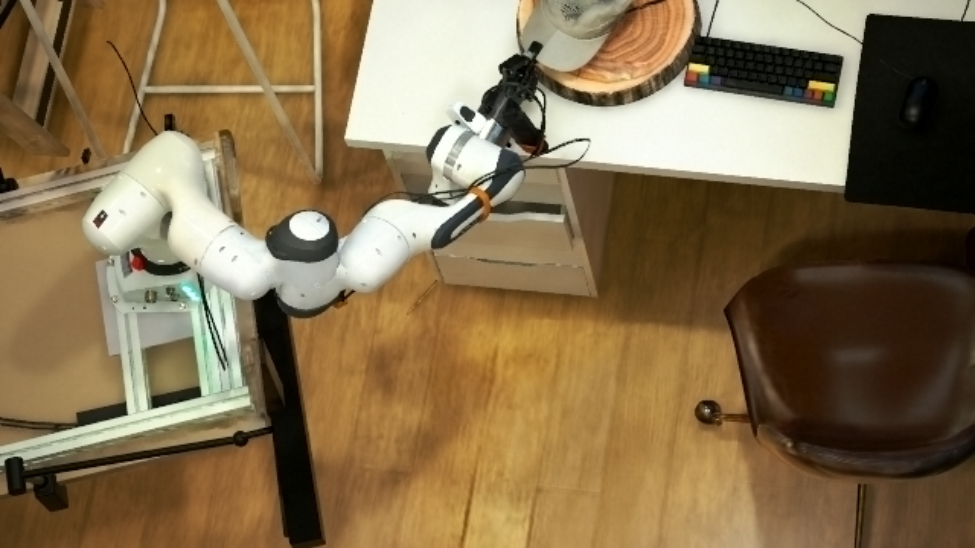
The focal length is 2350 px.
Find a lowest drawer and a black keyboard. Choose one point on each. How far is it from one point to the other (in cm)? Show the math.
Lowest drawer: at (488, 270), depth ≈ 509.2 cm
Black keyboard: at (794, 84), depth ≈ 443.6 cm
Difference in the image plane ≈ 67.6 cm
Depth difference = 509.2 - 443.6 = 65.6 cm
Distance = √(difference in the image plane² + depth difference²) = √(67.6² + 65.6²) = 94.2 cm
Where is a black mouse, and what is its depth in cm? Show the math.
Pixel: (920, 113)
Edge pixels: (910, 130), (928, 76)
Size in the image = √((928 - 910)² + (130 - 76)²) = 57 px
True size ≈ 11.2 cm
Depth = focal length × true size / size in the image = 2350 × 11.2 / 57 = 461.8 cm
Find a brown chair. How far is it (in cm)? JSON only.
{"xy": [809, 349], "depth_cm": 453.5}
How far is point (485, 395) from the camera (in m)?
5.106
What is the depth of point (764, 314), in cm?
456.0
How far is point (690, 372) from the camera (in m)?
5.063
